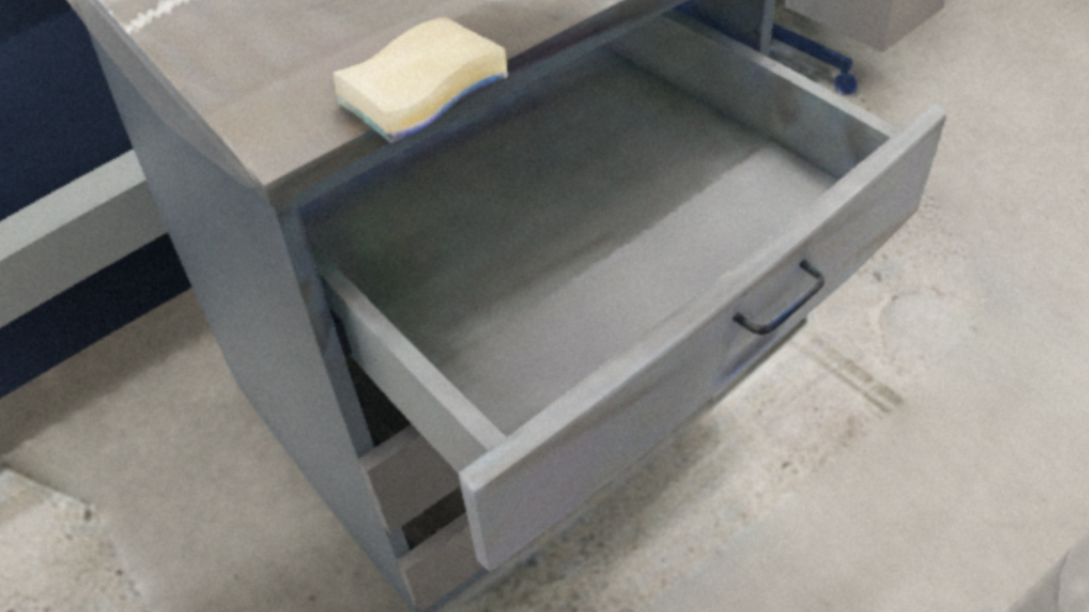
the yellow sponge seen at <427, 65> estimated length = 0.11m
